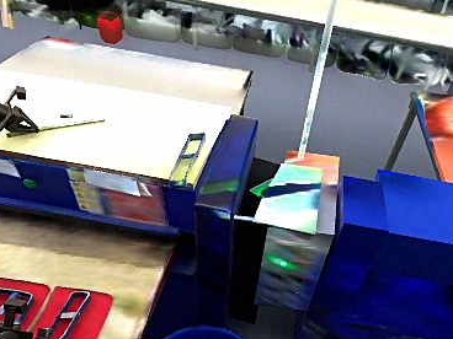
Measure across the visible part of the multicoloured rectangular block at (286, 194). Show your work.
True span ~ 18.6 cm
Edges: (266, 190), (318, 202)
Span in pixels = sqrt((318 - 266)**2 + (202 - 190)**2) = 53 px
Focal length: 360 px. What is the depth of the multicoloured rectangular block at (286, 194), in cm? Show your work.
Depth = focal length * true span / span in pixels = 360 * 18.6 / 53 = 126.3 cm
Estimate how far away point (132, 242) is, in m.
1.36
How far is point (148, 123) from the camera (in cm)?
131.7
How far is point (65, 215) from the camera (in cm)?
126.0
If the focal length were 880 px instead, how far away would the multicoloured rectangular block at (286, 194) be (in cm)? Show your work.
Depth = focal length * true span / span in pixels = 880 * 18.6 / 53 = 308.8 cm
